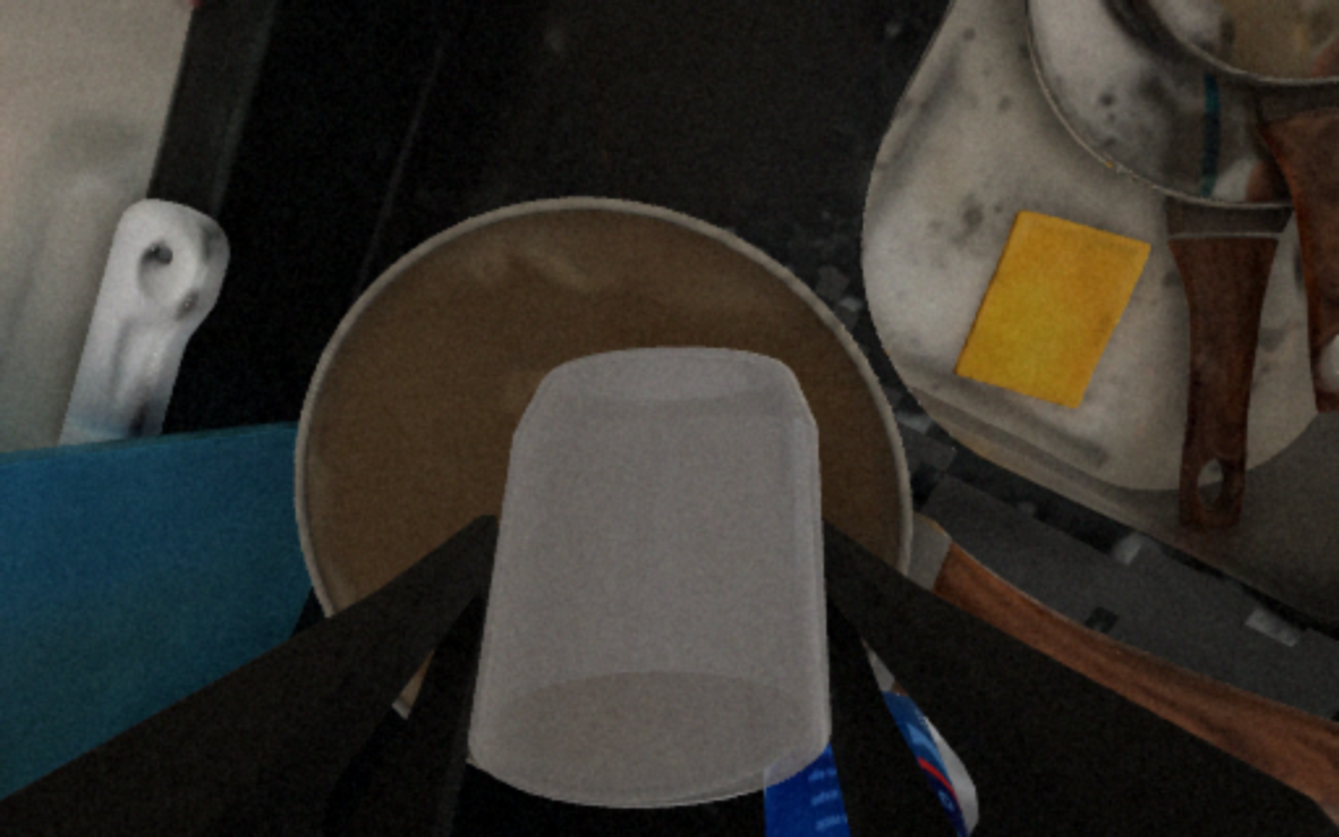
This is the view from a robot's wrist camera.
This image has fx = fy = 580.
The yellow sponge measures 0.08 m across.
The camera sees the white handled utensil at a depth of 0.17 m.
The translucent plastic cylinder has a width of 0.05 m.
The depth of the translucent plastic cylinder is 0.08 m.
